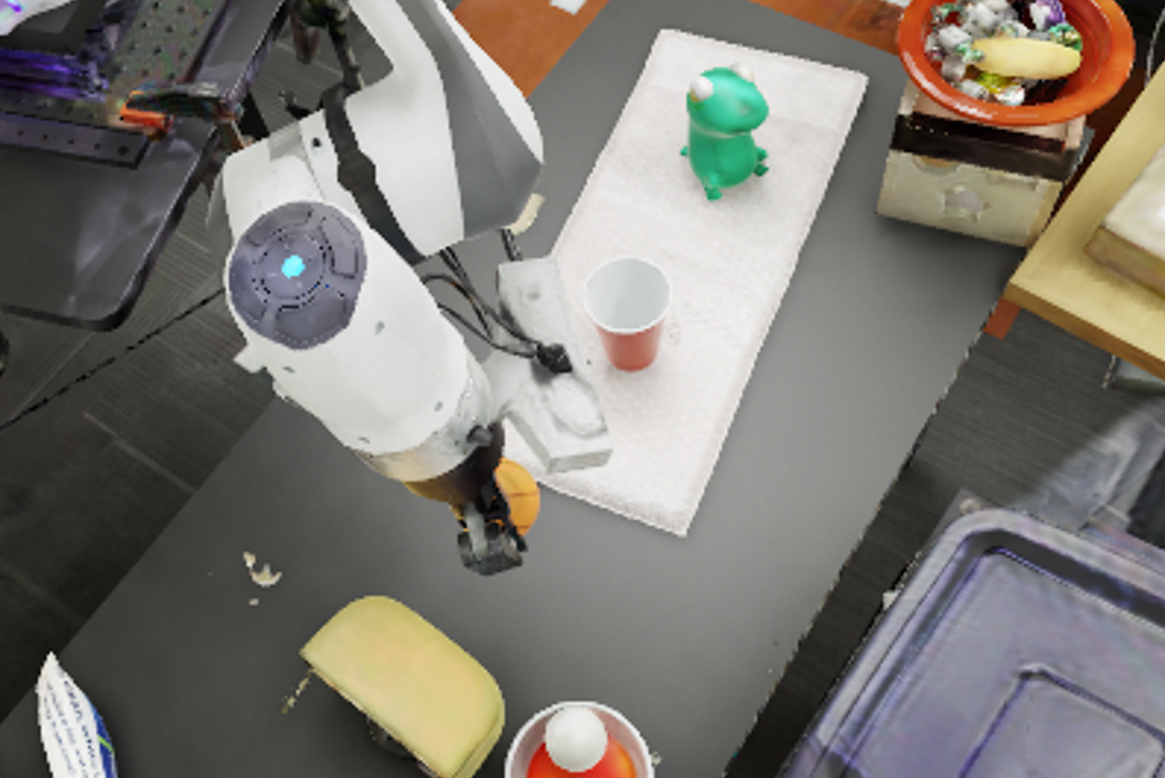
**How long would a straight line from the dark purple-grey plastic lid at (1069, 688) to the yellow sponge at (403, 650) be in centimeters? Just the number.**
44.5

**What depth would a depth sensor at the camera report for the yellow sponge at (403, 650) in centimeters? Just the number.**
88.0

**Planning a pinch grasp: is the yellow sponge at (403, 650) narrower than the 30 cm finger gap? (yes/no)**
Yes

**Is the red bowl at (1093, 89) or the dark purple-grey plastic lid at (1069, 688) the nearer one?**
dark purple-grey plastic lid

